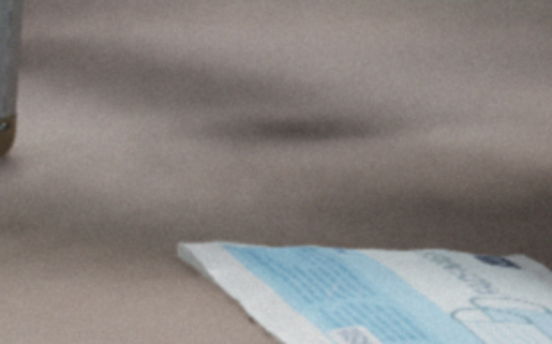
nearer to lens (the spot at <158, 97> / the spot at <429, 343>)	spot at <429, 343>
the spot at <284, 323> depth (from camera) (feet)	4.1
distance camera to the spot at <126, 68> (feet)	5.9
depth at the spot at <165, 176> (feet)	5.0
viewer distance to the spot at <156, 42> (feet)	6.2
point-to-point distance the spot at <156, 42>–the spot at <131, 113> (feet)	0.7
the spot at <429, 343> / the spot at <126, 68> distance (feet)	2.0
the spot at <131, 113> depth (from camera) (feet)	5.5
